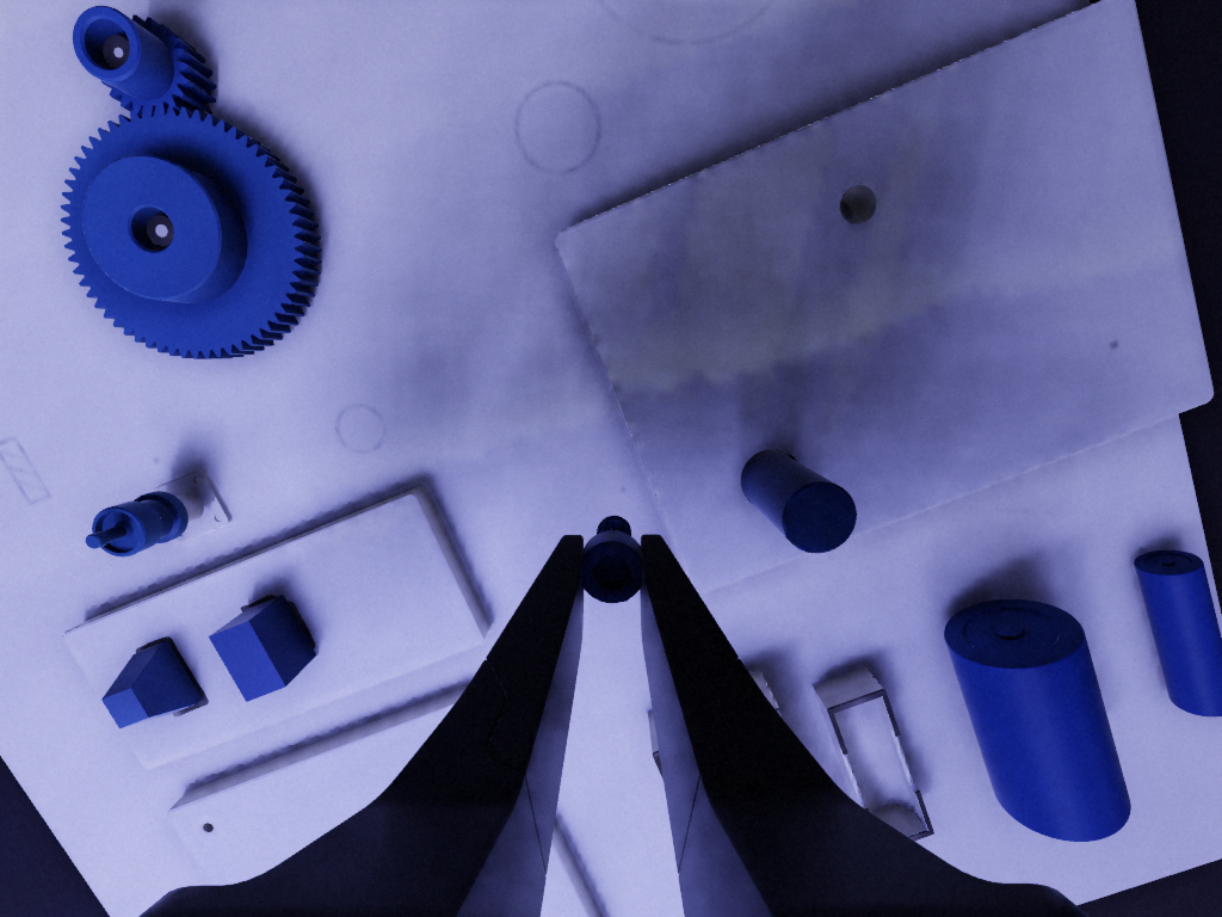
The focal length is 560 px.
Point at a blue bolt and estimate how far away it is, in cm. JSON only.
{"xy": [600, 554], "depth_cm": 10.7}
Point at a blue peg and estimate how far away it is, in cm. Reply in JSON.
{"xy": [779, 485], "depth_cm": 12.7}
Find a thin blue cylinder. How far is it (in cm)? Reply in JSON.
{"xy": [1190, 604], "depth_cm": 16.0}
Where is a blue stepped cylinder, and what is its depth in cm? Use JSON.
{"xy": [123, 529], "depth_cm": 14.2}
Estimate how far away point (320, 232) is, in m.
0.154
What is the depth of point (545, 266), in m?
0.156
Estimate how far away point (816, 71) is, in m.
0.148
